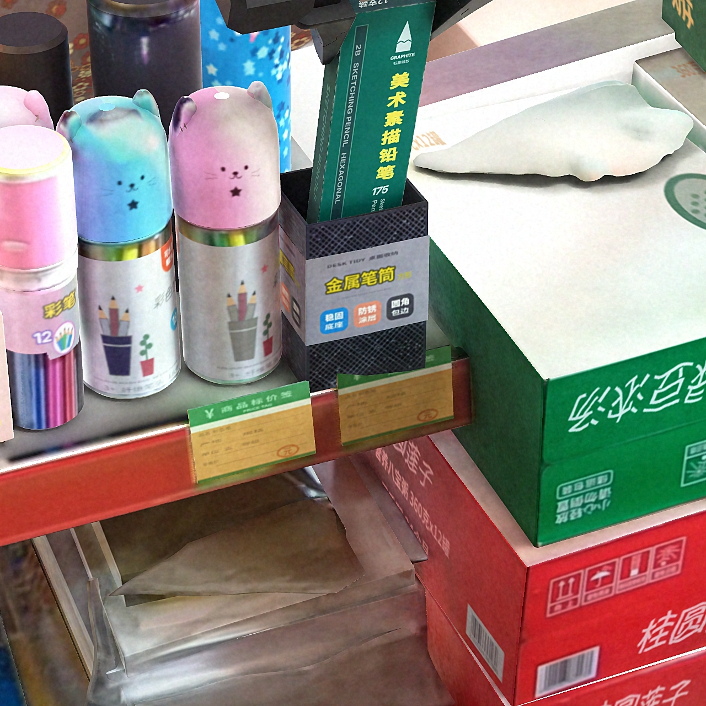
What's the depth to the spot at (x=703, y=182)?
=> around 116.5 centimeters
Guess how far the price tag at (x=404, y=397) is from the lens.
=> around 110.5 centimeters
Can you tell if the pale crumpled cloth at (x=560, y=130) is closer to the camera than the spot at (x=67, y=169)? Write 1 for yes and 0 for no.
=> 0
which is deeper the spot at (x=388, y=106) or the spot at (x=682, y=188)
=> the spot at (x=682, y=188)
